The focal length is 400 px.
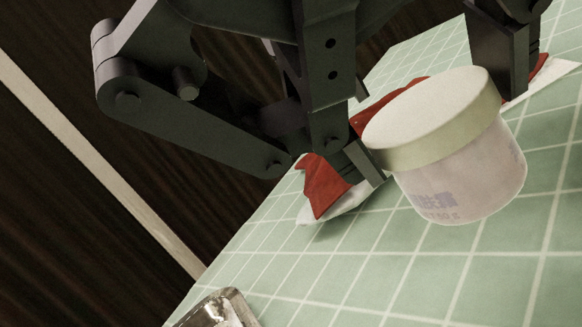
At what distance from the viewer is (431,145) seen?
0.441 ft

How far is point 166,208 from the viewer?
0.887 meters

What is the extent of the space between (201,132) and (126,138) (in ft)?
2.610

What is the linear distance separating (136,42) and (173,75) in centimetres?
1.1

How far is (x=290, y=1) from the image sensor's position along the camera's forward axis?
0.271 ft

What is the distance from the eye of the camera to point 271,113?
12.4 centimetres

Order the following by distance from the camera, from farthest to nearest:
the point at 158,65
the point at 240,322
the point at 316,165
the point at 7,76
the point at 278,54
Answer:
the point at 7,76 → the point at 316,165 → the point at 240,322 → the point at 278,54 → the point at 158,65

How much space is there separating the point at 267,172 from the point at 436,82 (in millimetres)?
89

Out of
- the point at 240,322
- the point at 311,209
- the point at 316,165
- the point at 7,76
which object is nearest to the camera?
the point at 240,322

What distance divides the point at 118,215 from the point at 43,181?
16.5 cm

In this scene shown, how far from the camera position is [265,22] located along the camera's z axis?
0.084m

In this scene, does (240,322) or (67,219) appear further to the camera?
(67,219)

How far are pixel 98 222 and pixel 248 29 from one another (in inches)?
30.01

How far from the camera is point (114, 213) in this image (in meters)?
0.803

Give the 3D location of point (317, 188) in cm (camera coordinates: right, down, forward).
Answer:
(2.4, 2.2, 36.1)

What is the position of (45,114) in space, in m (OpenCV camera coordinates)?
(-0.479, -0.095, 0.774)

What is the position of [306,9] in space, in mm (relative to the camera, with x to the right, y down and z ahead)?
(3, -29, 76)

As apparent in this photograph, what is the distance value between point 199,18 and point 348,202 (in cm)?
27.3

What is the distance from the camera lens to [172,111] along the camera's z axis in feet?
0.299

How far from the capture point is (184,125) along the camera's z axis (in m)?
0.095

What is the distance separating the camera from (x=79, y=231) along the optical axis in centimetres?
68.9

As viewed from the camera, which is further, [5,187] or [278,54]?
[5,187]
